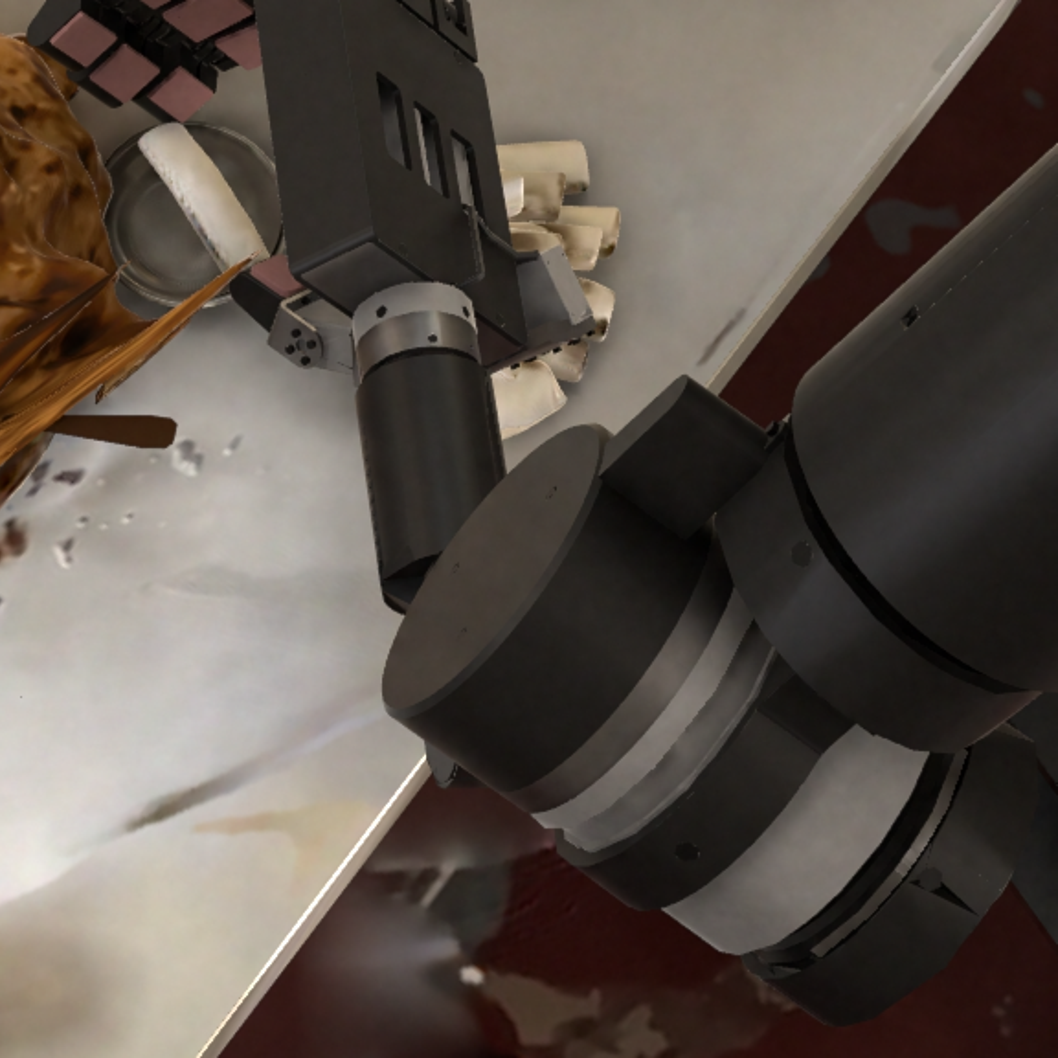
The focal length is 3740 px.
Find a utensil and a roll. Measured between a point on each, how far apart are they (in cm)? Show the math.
Utensil: at (147, 430), depth ≈ 147.9 cm
Roll: at (193, 191), depth ≈ 155.6 cm
Difference across the image ≈ 10.3 cm
Depth difference = 155.6 - 147.9 = 7.7 cm
Straight-line distance = √(difference across the image² + depth difference²) = √(10.3² + 7.7²) = 12.9 cm
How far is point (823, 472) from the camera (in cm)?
93.7
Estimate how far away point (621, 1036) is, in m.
2.327
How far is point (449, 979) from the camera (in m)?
2.340
